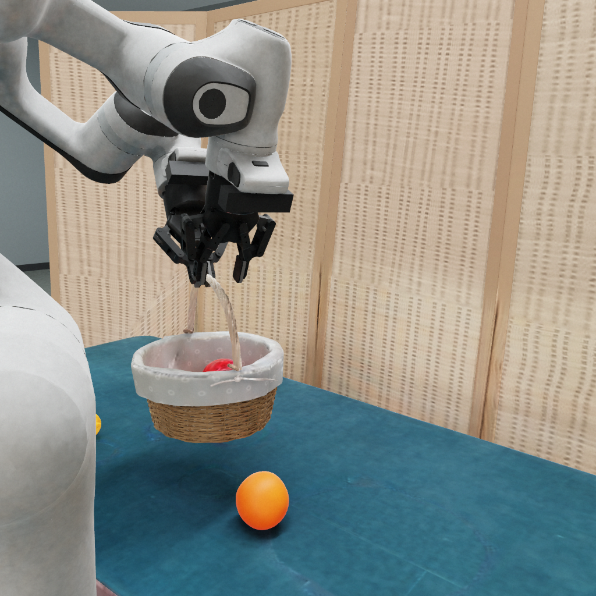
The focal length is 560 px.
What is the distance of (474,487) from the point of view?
0.929 metres

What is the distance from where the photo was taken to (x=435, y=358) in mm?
1392

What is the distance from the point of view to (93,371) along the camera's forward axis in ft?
4.508

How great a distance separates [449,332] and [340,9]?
2.755ft

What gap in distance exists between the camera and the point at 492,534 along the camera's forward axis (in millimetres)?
808

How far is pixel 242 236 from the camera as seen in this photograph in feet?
2.567

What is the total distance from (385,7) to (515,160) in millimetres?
481

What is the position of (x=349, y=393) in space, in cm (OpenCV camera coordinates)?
(14.2, 26.3, 153.6)

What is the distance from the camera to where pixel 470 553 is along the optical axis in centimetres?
76.2

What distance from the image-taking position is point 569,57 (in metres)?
1.138

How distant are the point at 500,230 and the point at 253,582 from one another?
0.919 metres

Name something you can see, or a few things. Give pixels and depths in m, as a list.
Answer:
- orange (258, 510): 0.759 m
- basket (224, 417): 0.794 m

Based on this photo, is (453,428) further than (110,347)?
No

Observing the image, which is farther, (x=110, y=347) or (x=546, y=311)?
(x=110, y=347)

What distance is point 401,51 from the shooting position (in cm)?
131.8

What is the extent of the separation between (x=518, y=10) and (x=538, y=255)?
518mm

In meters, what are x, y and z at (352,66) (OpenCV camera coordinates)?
(0.135, -0.574, 1.386)

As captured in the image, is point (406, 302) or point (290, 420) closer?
point (290, 420)
